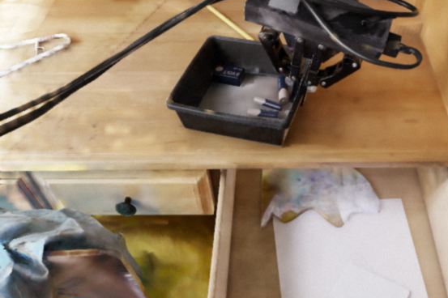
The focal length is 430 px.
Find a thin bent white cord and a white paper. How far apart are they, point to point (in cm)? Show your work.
Thin bent white cord: at (35, 40), depth: about 73.9 cm
White paper: at (385, 249), depth: about 65.8 cm
Difference across the image: about 67.7 cm
Depth difference = 73.9 - 65.8 = 8.1 cm
Total distance = sqrt(difference across the image^2 + depth difference^2) = sqrt(67.7^2 + 8.1^2) = 68.2 cm
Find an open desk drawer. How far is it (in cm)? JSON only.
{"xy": [445, 227], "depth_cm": 62.3}
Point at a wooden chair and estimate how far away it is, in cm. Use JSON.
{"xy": [78, 274], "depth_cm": 50.2}
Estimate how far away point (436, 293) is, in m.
0.614
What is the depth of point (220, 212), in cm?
58.0
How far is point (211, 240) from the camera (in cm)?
82.2
